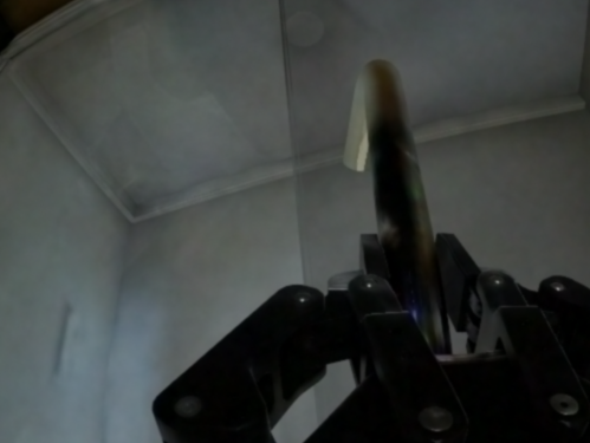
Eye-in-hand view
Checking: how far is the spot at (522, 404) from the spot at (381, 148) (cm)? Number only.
12.7
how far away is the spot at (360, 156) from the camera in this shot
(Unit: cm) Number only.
27.0
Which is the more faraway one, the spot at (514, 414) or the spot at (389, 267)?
spot at (389, 267)
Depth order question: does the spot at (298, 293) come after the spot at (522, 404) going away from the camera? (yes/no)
yes
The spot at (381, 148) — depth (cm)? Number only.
18.4
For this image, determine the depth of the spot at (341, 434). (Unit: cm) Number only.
7.5
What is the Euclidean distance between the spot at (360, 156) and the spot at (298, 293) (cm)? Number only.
16.6
